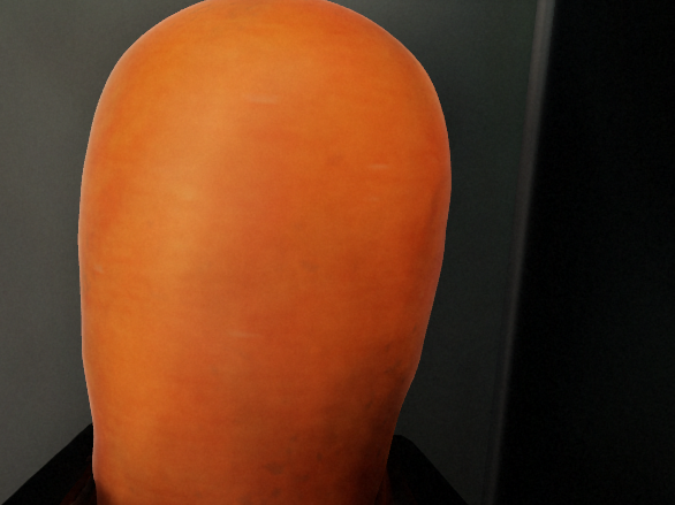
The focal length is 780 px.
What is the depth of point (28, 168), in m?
0.123
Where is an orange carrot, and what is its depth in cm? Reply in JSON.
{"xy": [247, 142], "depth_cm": 6.2}
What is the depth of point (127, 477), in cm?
7.4
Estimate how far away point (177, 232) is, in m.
0.064
